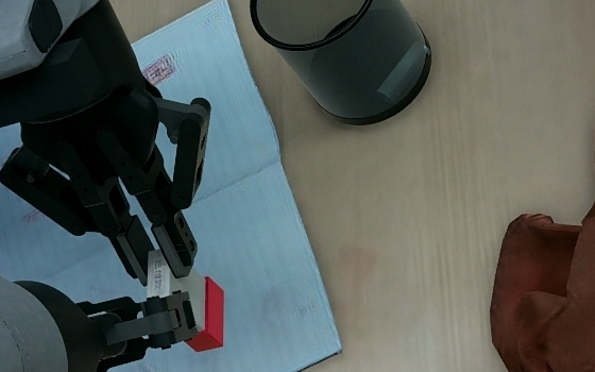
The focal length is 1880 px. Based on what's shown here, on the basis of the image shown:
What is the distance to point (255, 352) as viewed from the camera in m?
1.169

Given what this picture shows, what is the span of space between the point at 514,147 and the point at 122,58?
0.920 ft

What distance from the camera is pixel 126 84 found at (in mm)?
1013

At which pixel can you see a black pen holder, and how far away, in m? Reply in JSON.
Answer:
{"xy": [347, 32], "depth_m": 1.133}

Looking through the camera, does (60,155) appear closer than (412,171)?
Yes

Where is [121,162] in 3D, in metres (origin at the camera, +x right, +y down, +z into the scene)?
(-0.097, -0.013, 1.031)

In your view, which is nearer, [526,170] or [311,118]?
[526,170]

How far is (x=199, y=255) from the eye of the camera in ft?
4.006

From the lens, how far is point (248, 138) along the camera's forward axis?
1242mm

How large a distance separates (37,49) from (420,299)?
0.322 meters

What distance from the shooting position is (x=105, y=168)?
104.3 cm

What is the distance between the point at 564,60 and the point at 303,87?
18.1cm

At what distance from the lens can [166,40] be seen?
131.7cm

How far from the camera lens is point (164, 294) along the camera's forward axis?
1.064 meters

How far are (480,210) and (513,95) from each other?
0.268ft

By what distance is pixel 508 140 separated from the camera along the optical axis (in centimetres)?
116.8

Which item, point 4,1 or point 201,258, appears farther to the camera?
point 201,258

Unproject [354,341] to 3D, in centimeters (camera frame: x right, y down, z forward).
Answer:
(3.5, 9.5, 114.8)
